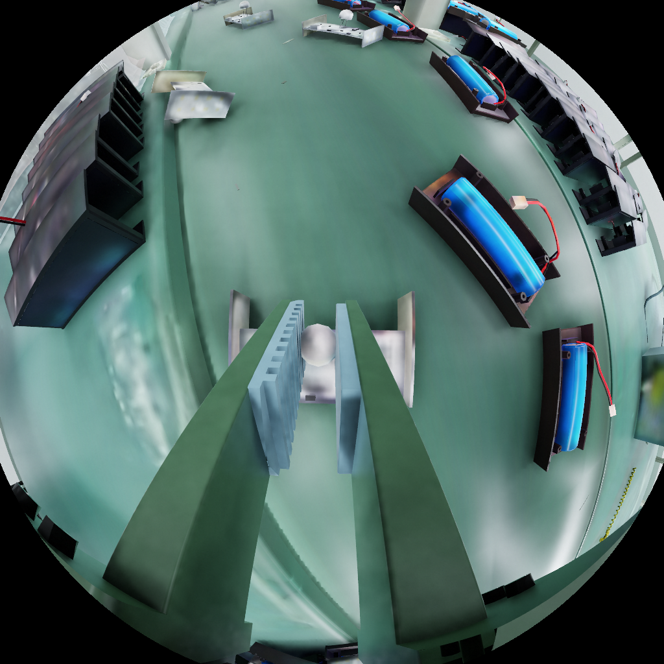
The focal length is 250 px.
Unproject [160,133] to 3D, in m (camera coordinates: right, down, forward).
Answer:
(-0.110, -0.127, 0.093)

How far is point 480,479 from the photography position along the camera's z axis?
107mm

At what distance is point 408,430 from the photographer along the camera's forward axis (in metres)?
0.028

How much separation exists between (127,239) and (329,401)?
11.4 cm

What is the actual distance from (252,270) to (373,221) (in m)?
0.063

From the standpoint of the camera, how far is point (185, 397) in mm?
88

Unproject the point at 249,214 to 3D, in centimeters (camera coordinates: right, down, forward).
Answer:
(-4.1, -5.9, 11.0)

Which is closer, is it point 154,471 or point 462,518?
point 154,471

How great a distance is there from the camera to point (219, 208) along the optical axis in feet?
0.360

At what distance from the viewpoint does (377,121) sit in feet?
0.369

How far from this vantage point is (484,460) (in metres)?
0.108

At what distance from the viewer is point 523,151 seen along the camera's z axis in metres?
0.114

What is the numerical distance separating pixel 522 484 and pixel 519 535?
63 millimetres

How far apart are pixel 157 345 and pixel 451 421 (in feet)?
0.465

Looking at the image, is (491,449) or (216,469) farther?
(491,449)

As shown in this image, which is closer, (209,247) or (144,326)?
(144,326)

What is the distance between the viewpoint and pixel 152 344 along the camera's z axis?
3.42 inches

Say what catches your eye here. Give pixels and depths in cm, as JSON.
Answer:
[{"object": "white panel", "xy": [181, 106], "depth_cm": 8.2}, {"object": "black battery case", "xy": [494, 264], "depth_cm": 10.0}]
